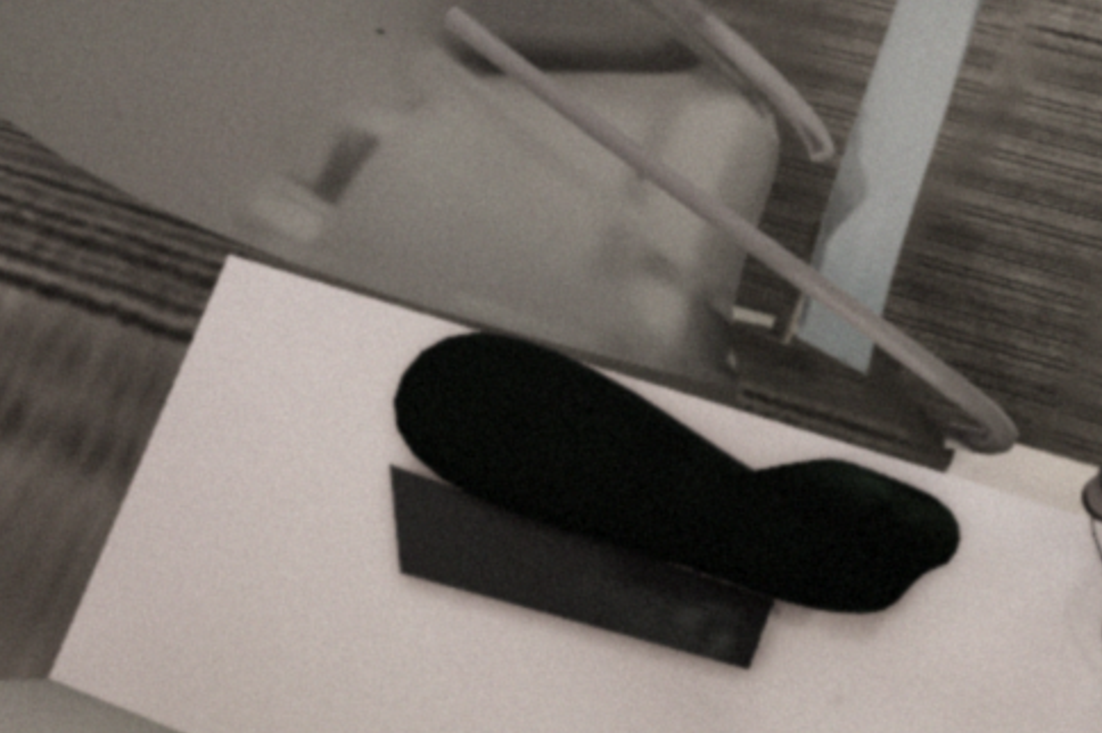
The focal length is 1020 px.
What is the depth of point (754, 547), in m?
1.212
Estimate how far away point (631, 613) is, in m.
1.245
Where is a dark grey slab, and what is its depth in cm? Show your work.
Pixel: (645, 599)
Endpoints: (394, 518), (758, 646)
Span in the image = √((758 - 394)² + (646 - 518)²) = 386 px
Physical span ≈ 48.8 cm
Depth = focal length · physical span / span in the image = 1020 · 48.8 / 386 = 129.0 cm
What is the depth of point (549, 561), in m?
1.271
